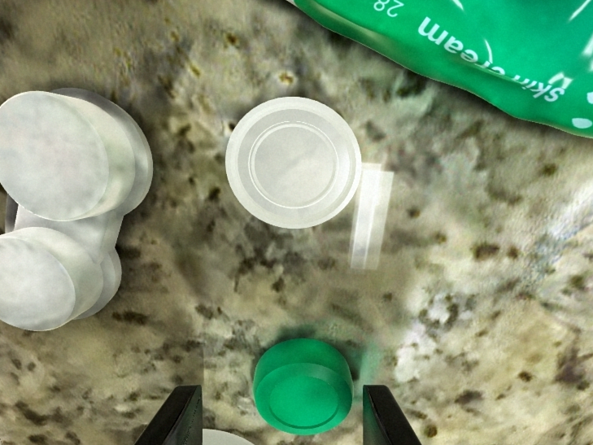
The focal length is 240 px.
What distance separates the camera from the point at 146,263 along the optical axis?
0.234 feet

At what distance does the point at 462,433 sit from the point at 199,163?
13.2cm

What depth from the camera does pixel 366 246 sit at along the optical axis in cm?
7.1

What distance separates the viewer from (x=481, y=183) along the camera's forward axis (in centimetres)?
6.6

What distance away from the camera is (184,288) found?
74 mm

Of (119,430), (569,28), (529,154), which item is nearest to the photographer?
(569,28)

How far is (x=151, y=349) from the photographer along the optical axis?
7.9 centimetres

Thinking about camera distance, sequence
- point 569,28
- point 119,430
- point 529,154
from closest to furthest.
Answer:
point 569,28 < point 529,154 < point 119,430

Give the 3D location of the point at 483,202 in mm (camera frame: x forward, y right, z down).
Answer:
(68, 52, -6)

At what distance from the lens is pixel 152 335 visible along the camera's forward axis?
0.08m

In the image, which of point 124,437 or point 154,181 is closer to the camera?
point 154,181

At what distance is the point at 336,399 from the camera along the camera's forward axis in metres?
0.07

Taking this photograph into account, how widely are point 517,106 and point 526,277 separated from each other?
52mm

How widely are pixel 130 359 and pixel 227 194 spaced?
0.07 meters

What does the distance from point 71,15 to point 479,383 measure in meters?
0.16

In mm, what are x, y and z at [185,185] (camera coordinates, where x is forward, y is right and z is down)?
(66, -31, -10)

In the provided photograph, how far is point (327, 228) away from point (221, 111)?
0.138 ft

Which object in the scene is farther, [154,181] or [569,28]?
[154,181]

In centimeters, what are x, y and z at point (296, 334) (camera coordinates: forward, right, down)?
(7.8, 0.0, 3.7)

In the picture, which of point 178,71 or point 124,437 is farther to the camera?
point 124,437

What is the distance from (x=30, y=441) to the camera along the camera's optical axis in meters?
0.09

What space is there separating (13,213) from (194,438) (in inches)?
3.02

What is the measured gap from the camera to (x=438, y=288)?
75 millimetres
